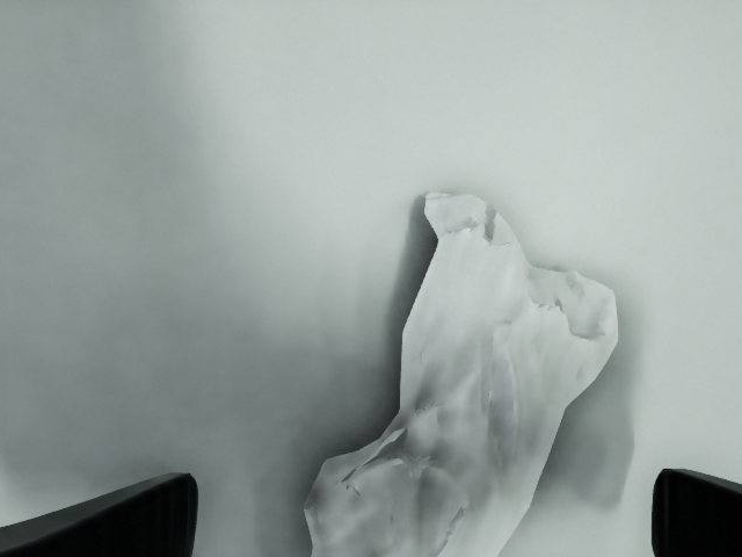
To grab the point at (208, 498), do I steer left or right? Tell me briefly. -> The answer is left.
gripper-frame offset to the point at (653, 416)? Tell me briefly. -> I'd say 5.6 centimeters right, 2.1 centimeters up and 0.9 centimeters forward.
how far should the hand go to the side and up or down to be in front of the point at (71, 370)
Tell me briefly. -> The offset is 8.4 centimeters left and 3.2 centimeters up.
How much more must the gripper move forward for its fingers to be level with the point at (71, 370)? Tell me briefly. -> 0.5 centimeters along the approach axis.
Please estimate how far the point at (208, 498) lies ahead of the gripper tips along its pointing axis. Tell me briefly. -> That'd be 1.4 centimeters.
